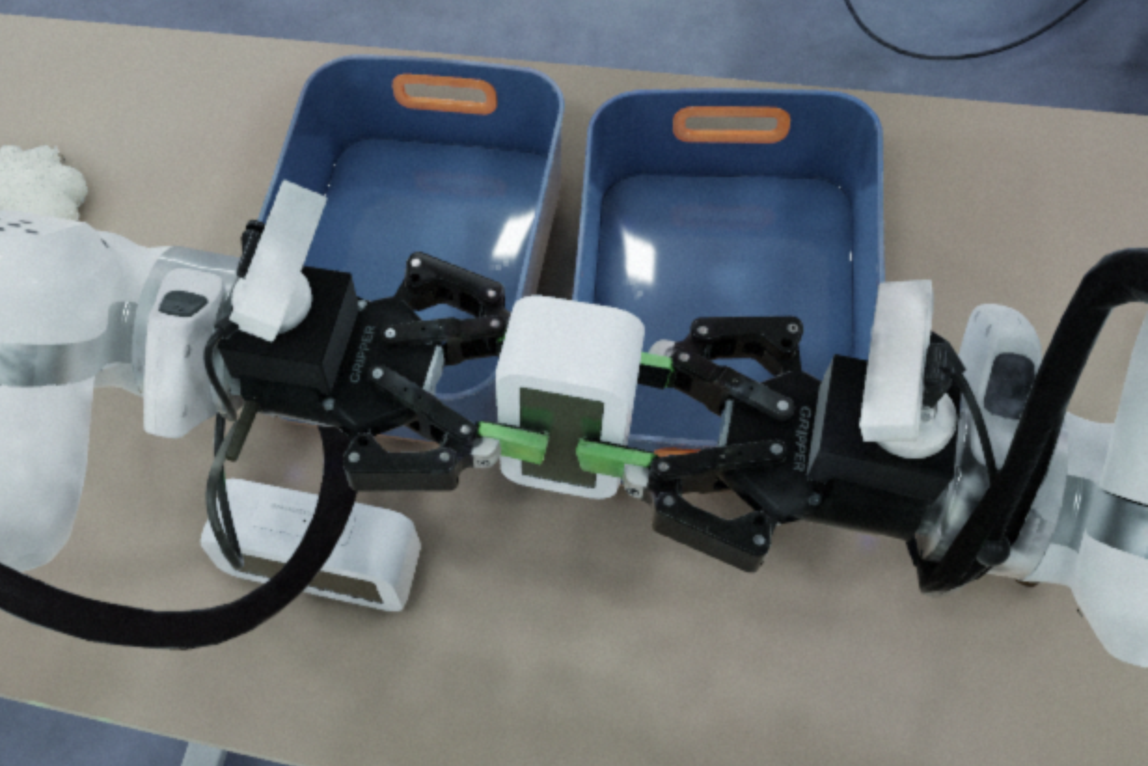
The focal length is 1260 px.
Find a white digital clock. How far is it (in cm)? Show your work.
Position in the image: (578, 345)
Edge pixels: (496, 386), (633, 407)
Apparent size = √((633 - 496)² + (407 - 386)²) = 139 px
True size ≈ 6.8 cm
Depth = focal length · true size / apparent size = 1260 · 6.8 / 139 = 61.6 cm
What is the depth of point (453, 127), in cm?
99.2
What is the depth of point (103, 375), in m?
0.698
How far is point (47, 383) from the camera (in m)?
0.611
